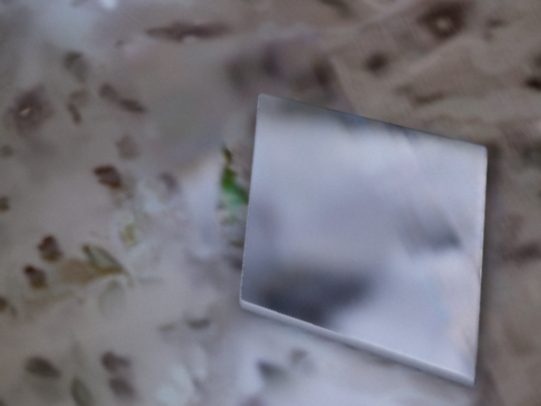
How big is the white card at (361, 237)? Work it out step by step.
Physical size: about 5.0 cm
Endpoints: (248, 210), (481, 267)
Apparent size = sqrt((481 - 248)^2 + (267 - 210)^2) = 240 px
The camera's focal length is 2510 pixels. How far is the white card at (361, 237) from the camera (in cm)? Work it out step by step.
Depth = focal length * physical size / apparent size = 2510 * 5.0 / 240 = 52.3 cm
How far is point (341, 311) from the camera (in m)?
0.504
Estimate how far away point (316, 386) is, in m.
0.499
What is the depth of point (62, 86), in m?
0.542
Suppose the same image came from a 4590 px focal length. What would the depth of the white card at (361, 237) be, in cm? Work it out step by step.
Depth = focal length * physical size / apparent size = 4590 * 5.0 / 240 = 95.6 cm
